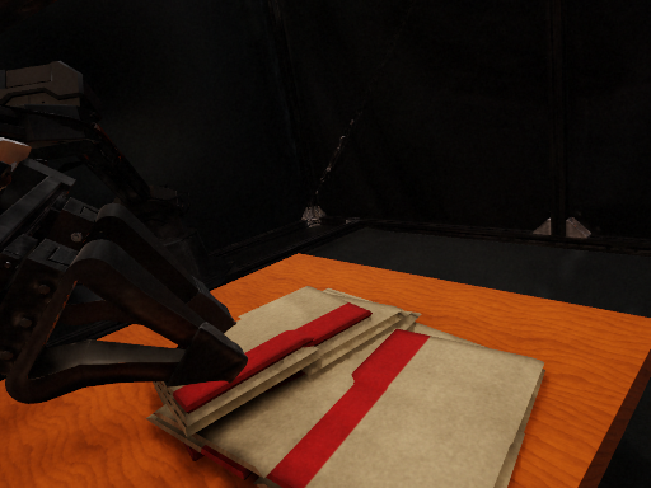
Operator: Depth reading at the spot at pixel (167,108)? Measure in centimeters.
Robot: 85.0
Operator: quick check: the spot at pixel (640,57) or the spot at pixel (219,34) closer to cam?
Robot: spot at pixel (640,57)
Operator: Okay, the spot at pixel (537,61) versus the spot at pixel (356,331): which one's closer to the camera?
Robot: spot at pixel (356,331)
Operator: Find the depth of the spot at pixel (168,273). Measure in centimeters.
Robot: 18.6
